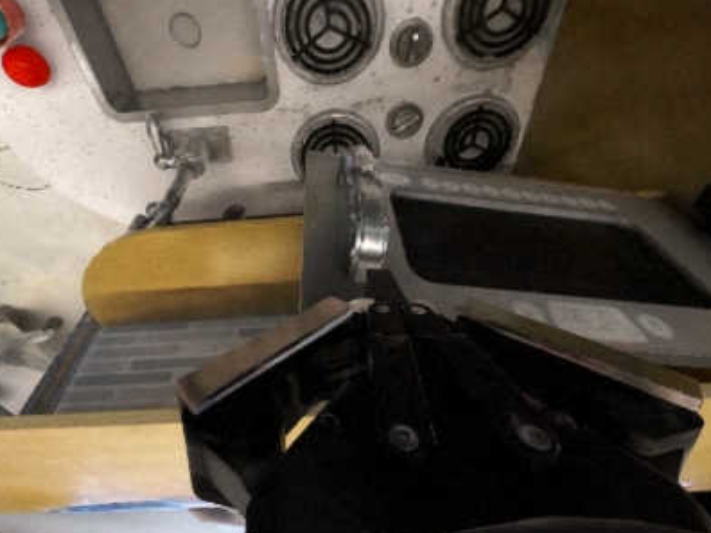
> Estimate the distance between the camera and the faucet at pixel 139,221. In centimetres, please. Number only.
42.3
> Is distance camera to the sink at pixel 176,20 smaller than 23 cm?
No.
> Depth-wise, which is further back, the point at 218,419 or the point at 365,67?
point at 365,67
